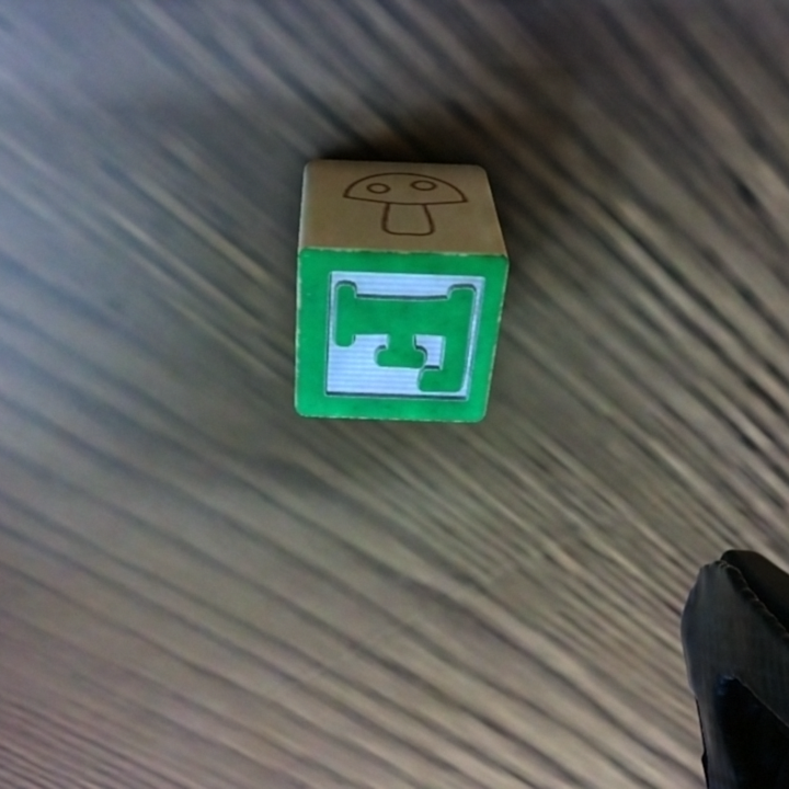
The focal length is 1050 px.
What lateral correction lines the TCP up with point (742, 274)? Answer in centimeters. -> Right: 7.1 cm
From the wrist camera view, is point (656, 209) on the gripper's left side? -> No
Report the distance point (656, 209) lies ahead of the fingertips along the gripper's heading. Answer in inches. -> Approximately 3.5 in
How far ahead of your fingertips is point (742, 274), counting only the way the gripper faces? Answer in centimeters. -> Approximately 8.9 cm
